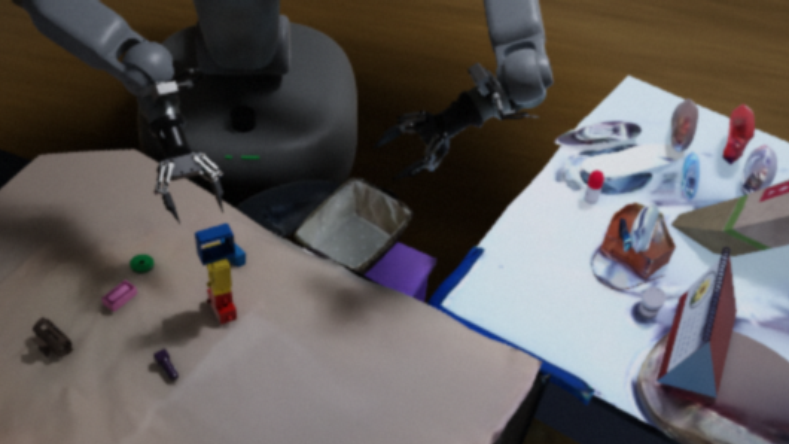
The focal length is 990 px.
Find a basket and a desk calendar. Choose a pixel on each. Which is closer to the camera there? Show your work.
Basket: pixel (368, 218), depth: about 231.4 cm
Desk calendar: pixel (710, 324), depth: about 181.5 cm
Compare the depths: 181.5 < 231.4
Closer to the camera: desk calendar
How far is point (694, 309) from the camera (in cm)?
195.3
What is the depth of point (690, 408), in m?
1.92
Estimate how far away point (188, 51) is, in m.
2.52
